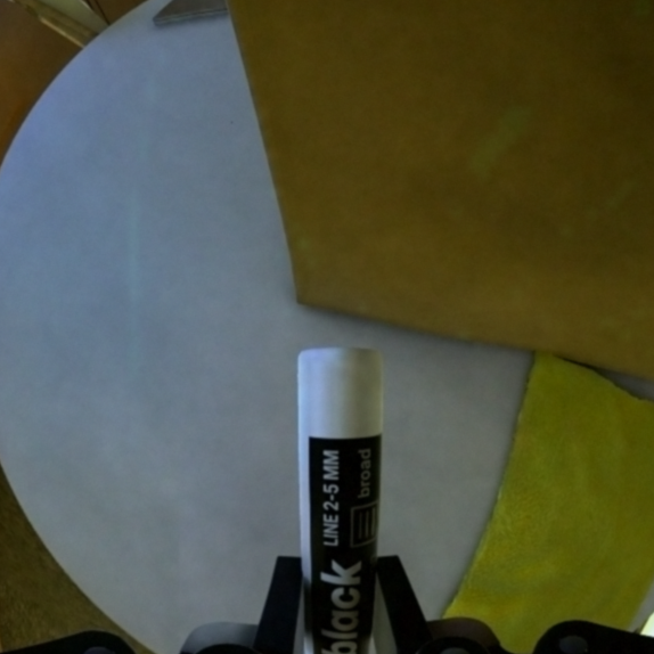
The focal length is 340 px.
Operator: distance camera the surface at (73, 440)
Robot: Relative to the camera, the surface at (73, 440) sits at a depth of 22.2 centimeters.
Operator: From where the camera stands, is the surface at (275, 158) or the surface at (325, 286) closer?
Robot: Of the two, the surface at (275, 158) and the surface at (325, 286), the one nearest the camera is the surface at (275, 158).
Operator: does the camera sit more than 18 centimeters from the surface at (182, 289)
(Y/N)
Robot: Y
